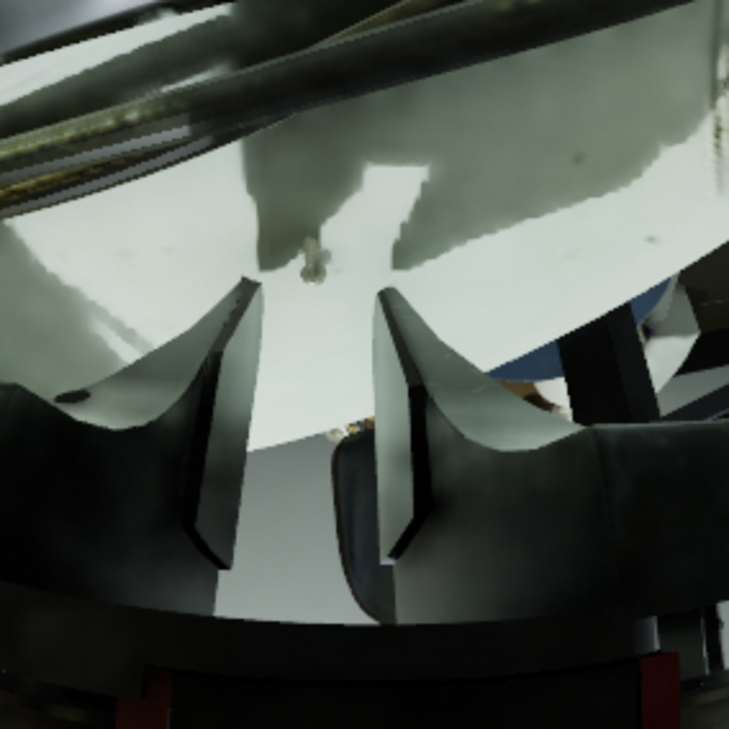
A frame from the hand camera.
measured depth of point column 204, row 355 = 94 millimetres
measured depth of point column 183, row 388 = 82 millimetres
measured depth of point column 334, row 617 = 1692 millimetres
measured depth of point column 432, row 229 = 139 millimetres
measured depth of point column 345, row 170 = 121 millimetres
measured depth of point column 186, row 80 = 97 millimetres
